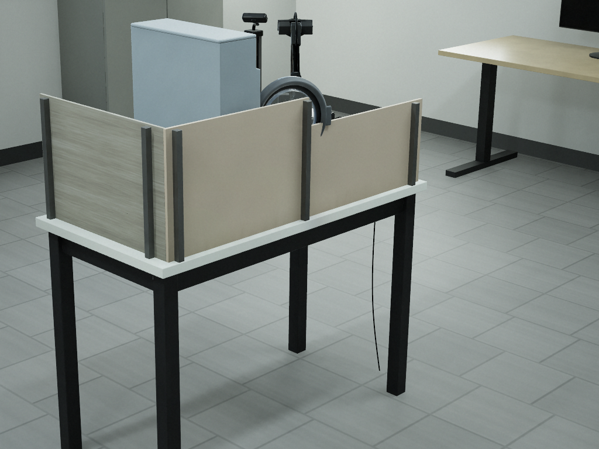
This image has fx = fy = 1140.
How far is the surface at (382, 259) from me, looking through this camera?
a) 7.48 m b) 10.60 m c) 5.28 m d) 3.73 m
Answer: c
The surface at (190, 105) and the surface at (245, 347): which one is nearer to the camera?
a) the surface at (190, 105) b) the surface at (245, 347)
Answer: a
How far is the surface at (190, 105) to the surface at (416, 134)?
a) 0.85 m b) 0.39 m
Answer: a
Compare the surface at (430, 435) with the surface at (368, 317): which one is closer to the camera?
a) the surface at (430, 435) b) the surface at (368, 317)
Answer: a
